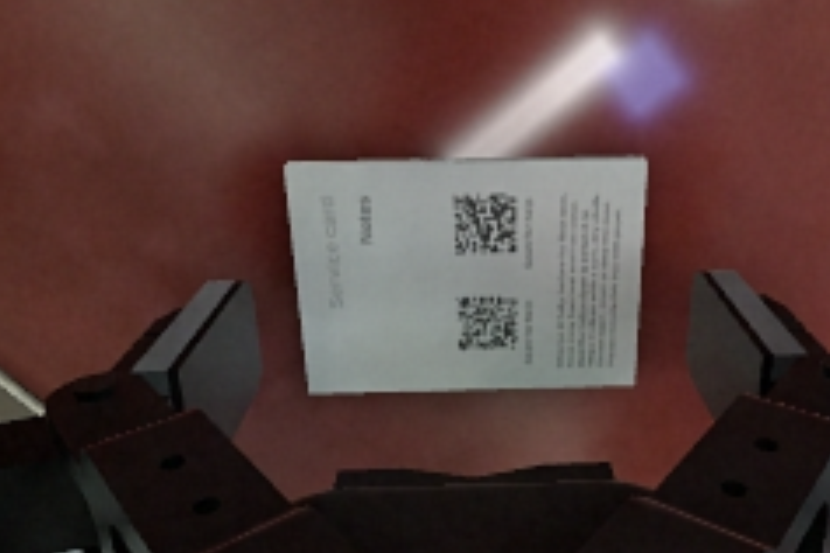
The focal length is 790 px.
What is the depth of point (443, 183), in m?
0.155
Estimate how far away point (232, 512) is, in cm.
7.2
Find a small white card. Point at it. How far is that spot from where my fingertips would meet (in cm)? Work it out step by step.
Where the fingertips would meet: at (475, 313), depth ≈ 15.4 cm
Small white card: at (404, 285), depth ≈ 16.2 cm
Ahead = object depth - fingertip depth = 16.2 - 15.4 = 0.8 cm
Right of the fingertips ≈ -1.5 cm
Down from the fingertips ≈ -0.5 cm
Total distance = sqrt(ahead^2 + right^2 + down^2) = sqrt(0.8^2 + (-1.5)^2 + (-0.5)^2) = 1.8 cm
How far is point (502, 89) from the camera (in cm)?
15.3
